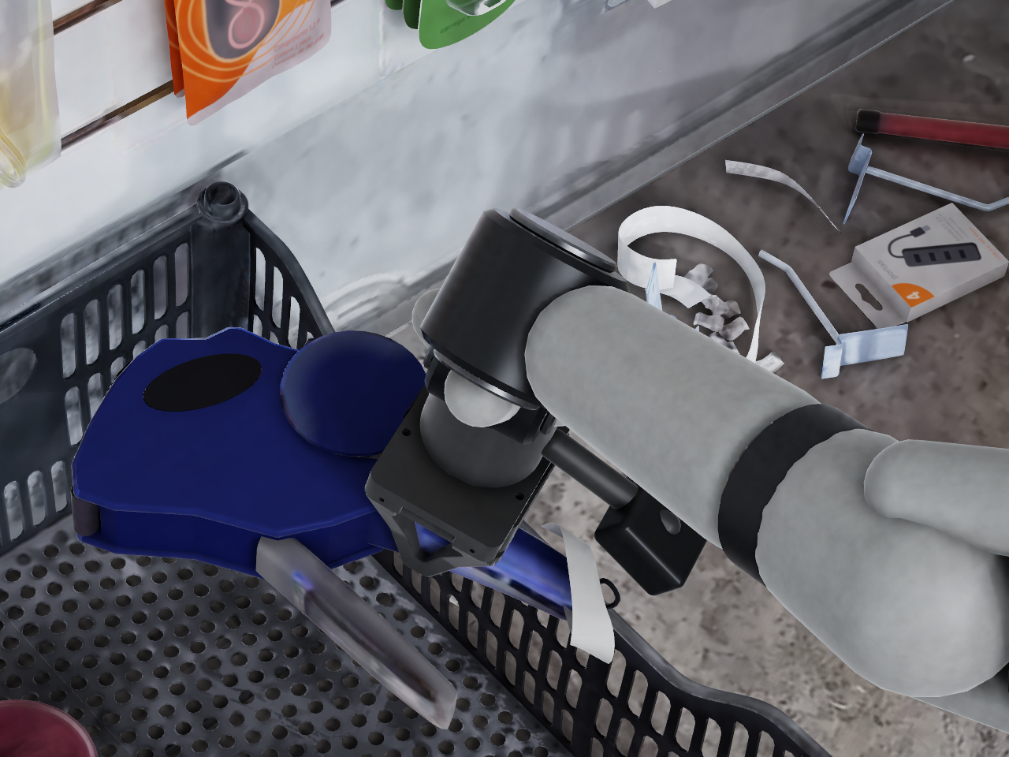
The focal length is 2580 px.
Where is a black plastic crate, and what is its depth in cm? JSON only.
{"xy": [214, 233], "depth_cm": 139.3}
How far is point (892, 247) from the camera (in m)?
1.644
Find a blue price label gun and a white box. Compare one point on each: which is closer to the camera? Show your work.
Blue price label gun: at (251, 448), depth ≈ 119.9 cm
White box: at (954, 257), depth ≈ 164.2 cm
Comparison: 119.9 < 164.2
Closer to the camera: blue price label gun
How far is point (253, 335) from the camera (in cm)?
123.9
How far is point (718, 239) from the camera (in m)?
1.649
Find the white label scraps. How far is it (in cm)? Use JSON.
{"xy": [730, 330], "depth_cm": 160.8}
